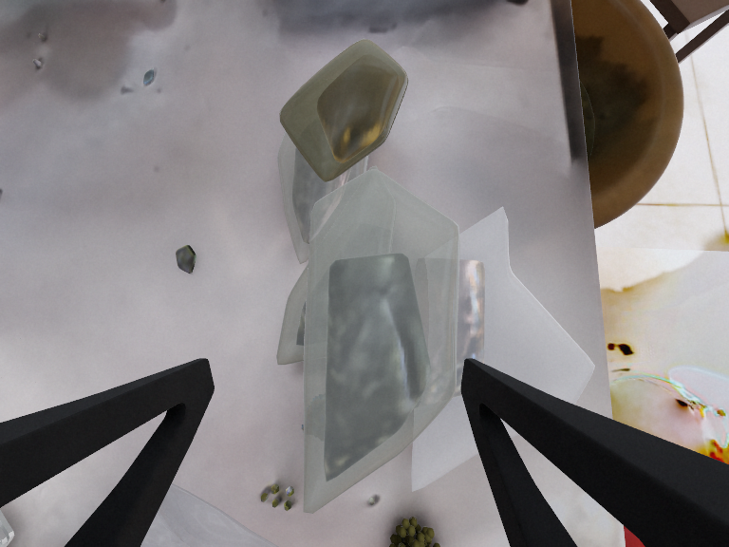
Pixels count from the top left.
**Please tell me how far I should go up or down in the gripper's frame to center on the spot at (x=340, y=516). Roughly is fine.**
5 in down

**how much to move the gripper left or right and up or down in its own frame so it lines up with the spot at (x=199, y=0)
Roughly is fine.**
5 in to the left / 8 in up

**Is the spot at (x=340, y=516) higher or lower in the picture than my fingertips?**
lower

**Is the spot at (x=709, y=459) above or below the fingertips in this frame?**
below

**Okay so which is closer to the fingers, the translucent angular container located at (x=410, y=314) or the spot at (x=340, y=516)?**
the translucent angular container located at (x=410, y=314)

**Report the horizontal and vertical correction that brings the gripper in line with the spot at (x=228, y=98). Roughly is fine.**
4 in to the left / 5 in up

